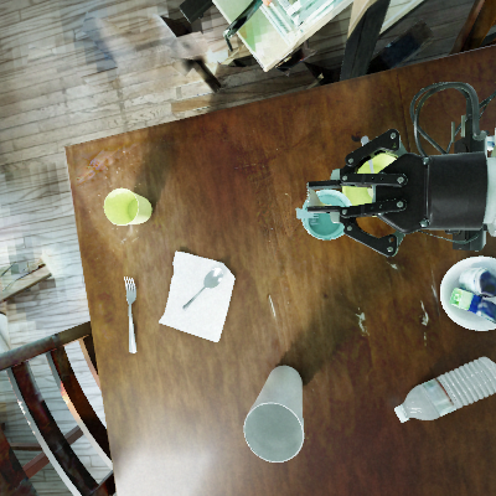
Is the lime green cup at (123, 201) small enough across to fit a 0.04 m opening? No.
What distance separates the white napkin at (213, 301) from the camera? 0.781 m.
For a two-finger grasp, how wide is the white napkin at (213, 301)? 0.135 m.
